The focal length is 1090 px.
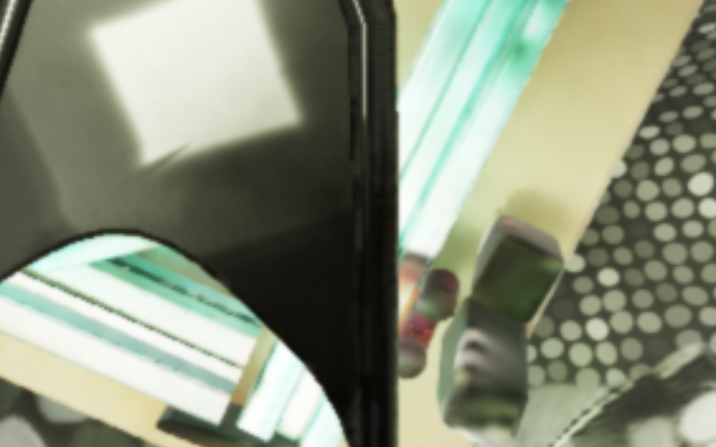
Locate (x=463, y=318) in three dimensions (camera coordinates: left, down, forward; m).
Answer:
(-0.036, 0.032, 0.367)

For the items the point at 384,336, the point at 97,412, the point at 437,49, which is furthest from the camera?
the point at 97,412

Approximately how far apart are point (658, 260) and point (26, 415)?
303 mm

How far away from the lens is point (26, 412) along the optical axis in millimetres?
517

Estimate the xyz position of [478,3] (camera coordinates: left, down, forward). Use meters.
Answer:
(-0.041, -0.074, 0.368)

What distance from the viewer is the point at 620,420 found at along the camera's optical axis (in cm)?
45.4

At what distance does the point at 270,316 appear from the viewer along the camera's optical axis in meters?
0.126

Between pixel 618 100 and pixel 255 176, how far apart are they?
0.307 m

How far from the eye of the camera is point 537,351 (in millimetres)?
473

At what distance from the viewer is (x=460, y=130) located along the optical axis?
377 mm

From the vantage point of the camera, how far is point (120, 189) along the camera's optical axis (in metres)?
0.123

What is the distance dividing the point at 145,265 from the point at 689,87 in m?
0.284

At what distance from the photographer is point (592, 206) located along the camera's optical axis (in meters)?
0.413

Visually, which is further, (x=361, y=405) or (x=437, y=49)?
(x=437, y=49)

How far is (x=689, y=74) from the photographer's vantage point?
0.544 metres

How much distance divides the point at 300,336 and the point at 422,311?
0.800 feet
